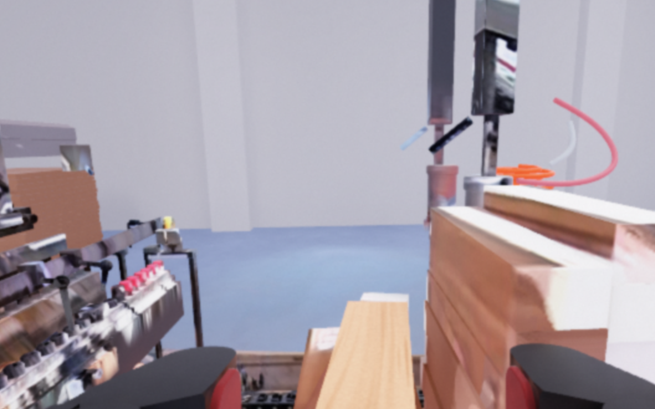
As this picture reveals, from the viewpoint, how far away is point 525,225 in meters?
0.27

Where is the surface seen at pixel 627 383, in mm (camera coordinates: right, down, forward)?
(87, 52, 107)

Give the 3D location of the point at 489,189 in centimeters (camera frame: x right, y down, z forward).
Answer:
(14.2, -0.9, 34.1)

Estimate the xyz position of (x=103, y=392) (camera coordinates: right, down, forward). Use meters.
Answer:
(-0.060, 0.054, 0.123)

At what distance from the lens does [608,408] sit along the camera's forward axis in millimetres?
90

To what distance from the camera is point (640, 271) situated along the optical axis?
0.572 ft

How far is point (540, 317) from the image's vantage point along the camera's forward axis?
0.556ft

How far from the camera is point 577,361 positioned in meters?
0.13

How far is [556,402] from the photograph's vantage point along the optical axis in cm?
10.3

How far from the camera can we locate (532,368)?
0.12 meters

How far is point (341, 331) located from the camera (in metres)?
0.25

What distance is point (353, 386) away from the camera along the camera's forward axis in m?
0.19

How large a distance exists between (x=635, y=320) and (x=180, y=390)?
19.2 cm
